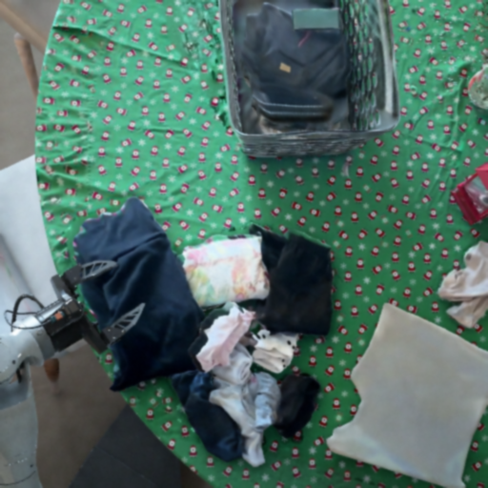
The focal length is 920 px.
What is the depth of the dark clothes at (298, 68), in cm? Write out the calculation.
Physical span: about 22.6 cm
Opposite edges: (242, 68), (351, 68)
Span in pixels = 351 - 242 = 109 px
Depth = focal length * physical span / span in pixels = 920 * 22.6 / 109 = 190.8 cm
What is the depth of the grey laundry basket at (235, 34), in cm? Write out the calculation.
Physical span: about 32.8 cm
Opposite edges: (225, 81), (396, 68)
Span in pixels = sqrt((396 - 225)^2 + (81 - 68)^2) = 171 px
Depth = focal length * physical span / span in pixels = 920 * 32.8 / 171 = 176.5 cm
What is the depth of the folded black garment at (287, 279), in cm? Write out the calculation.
Physical span: about 20.6 cm
Opposite edges: (279, 332), (295, 229)
Span in pixels = sqrt((295 - 279)^2 + (332 - 229)^2) = 104 px
Depth = focal length * physical span / span in pixels = 920 * 20.6 / 104 = 182.2 cm
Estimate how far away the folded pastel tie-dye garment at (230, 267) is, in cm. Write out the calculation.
Physical span: about 15.3 cm
Opposite edges: (185, 278), (262, 260)
Span in pixels = sqrt((262 - 185)^2 + (278 - 260)^2) = 79 px
Depth = focal length * physical span / span in pixels = 920 * 15.3 / 79 = 178.2 cm
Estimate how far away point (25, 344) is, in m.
1.421
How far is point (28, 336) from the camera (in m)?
1.428
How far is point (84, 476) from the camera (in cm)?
238.3
